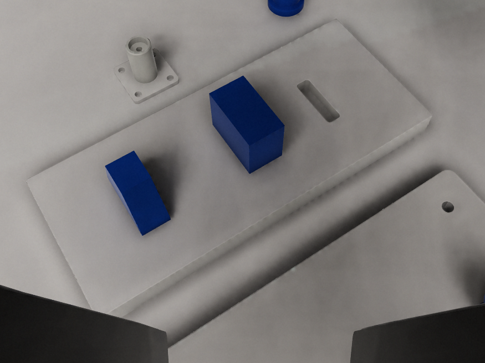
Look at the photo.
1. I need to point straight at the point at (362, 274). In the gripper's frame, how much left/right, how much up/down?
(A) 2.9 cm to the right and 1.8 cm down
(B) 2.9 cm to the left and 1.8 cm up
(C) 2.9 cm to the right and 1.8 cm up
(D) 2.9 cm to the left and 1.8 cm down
A
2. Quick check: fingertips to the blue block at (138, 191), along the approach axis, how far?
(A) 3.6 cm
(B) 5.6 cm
B
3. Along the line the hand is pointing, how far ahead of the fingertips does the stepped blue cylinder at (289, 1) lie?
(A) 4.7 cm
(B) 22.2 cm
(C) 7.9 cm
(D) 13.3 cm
D
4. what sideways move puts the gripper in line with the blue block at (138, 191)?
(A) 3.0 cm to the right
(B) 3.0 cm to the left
B
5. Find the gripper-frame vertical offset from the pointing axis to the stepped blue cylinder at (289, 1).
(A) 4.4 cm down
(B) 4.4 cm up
B
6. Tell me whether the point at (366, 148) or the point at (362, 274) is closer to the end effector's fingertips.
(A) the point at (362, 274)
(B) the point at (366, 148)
A
